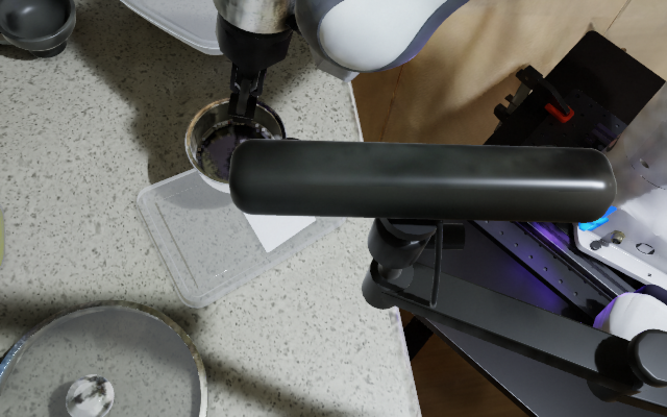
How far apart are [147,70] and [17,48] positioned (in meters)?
0.174

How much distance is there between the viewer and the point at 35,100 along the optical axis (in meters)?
0.879

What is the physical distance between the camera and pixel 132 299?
780 millimetres

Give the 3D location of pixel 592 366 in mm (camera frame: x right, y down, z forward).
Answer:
(142, 87, 375)

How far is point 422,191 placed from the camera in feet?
0.974

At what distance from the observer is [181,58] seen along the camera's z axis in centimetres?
93.1

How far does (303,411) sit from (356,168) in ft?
1.675

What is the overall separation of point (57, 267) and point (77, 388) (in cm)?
18.0

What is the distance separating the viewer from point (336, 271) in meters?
0.821

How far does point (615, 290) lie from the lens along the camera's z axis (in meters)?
0.905

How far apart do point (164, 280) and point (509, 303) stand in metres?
0.501

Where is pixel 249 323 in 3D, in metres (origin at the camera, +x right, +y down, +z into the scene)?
(-0.096, 0.132, 0.782)

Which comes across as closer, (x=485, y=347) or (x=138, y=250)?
(x=138, y=250)

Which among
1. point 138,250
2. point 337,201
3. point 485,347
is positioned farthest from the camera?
point 485,347

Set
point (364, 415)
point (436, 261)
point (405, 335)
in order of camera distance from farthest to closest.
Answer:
point (405, 335) → point (364, 415) → point (436, 261)

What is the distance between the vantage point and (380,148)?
304mm

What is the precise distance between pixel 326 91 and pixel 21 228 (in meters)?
0.423

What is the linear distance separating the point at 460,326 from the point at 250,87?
380mm

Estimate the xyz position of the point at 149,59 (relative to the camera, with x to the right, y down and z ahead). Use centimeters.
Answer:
(-24.9, -20.1, 92.5)

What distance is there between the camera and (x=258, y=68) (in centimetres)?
66.6

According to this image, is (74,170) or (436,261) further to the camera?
(74,170)

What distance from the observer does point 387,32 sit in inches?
19.14
